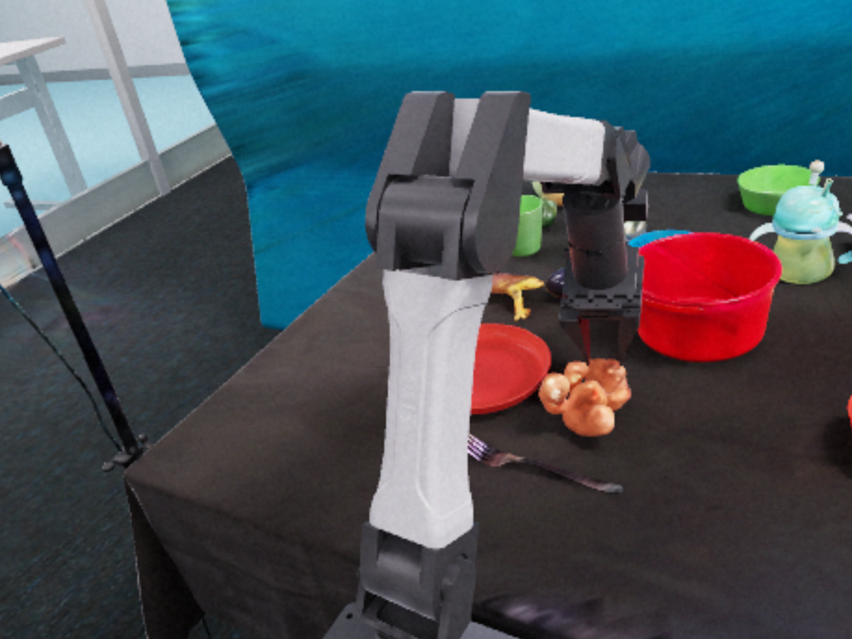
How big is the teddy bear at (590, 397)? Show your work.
Real size ≈ 9.5 cm
Opposite edges: (544, 405), (630, 392)
Apparent size = √((630 − 544)² + (405 − 392)²) = 87 px
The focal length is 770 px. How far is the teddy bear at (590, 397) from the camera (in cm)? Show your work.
Distance from the camera = focal length × real size ÷ apparent size = 770 × 9.5 ÷ 87 = 84.1 cm
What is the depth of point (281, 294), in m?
2.104
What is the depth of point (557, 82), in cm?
143.0
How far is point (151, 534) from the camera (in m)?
1.008
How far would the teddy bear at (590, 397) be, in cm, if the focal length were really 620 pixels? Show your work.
Distance from the camera = focal length × real size ÷ apparent size = 620 × 9.5 ÷ 87 = 67.7 cm
